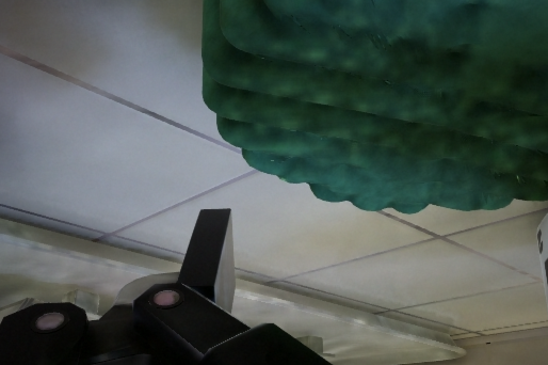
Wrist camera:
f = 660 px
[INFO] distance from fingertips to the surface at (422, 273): 21.3 cm.
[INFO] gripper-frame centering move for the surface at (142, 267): Left 10.3 cm; down 8.6 cm.
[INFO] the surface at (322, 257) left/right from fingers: Left 1.3 cm.
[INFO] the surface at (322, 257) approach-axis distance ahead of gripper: 15.3 cm.
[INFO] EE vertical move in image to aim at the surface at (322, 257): Down.
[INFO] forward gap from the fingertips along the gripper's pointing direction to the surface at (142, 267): 13.1 cm.
